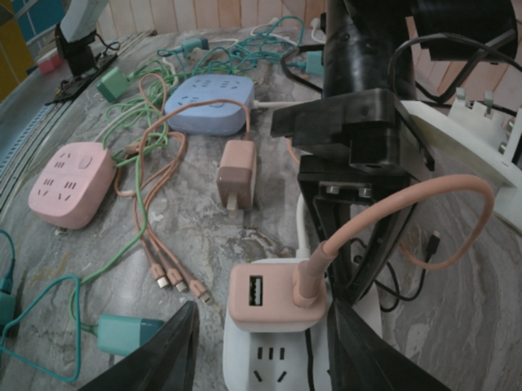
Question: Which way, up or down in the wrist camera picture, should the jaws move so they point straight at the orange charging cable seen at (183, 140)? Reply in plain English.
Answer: Nudge it up.

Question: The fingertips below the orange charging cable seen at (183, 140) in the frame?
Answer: Yes.

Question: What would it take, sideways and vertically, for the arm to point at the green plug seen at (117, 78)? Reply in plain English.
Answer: The offset is 22.2cm left and 12.9cm up.

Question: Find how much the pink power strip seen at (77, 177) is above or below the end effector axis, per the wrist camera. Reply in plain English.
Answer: 2.2cm up.

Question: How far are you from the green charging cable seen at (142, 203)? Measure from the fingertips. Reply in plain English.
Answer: 12.8cm in a straight line.

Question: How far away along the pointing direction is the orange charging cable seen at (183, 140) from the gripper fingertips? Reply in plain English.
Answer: I'd say 18.6cm.

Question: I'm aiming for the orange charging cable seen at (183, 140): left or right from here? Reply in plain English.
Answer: Confirmed: left.

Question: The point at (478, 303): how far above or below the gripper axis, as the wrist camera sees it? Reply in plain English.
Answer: Moving 6.8cm down aligns it.

